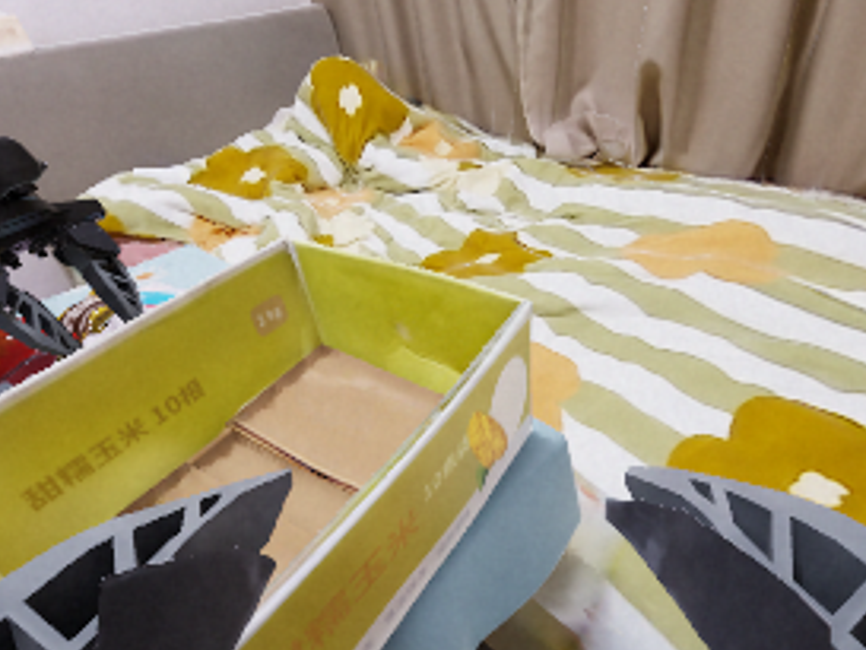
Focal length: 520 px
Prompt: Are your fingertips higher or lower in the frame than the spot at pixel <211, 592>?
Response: higher

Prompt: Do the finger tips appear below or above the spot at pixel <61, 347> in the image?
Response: below

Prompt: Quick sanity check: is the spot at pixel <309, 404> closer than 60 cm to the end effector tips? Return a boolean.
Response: true

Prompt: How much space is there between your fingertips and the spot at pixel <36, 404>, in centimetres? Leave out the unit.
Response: 35.0

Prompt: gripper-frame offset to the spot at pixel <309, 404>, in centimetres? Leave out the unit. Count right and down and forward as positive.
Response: -13.0, 10.4, 33.9

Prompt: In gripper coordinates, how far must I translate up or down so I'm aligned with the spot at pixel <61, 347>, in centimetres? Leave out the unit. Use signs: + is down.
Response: 3.2

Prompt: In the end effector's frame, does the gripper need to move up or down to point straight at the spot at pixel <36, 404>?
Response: down

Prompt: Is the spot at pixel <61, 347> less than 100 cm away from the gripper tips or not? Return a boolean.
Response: true

